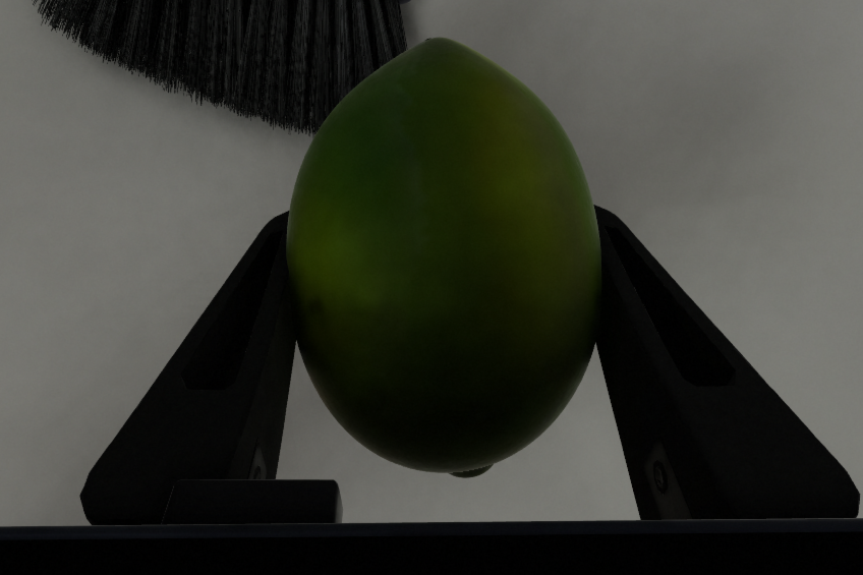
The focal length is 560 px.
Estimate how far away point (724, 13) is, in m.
0.234
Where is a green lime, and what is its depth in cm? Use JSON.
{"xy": [470, 310], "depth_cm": 8.6}
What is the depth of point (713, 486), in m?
0.067
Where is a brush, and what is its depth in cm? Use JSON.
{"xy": [315, 40], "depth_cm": 19.1}
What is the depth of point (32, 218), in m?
0.242
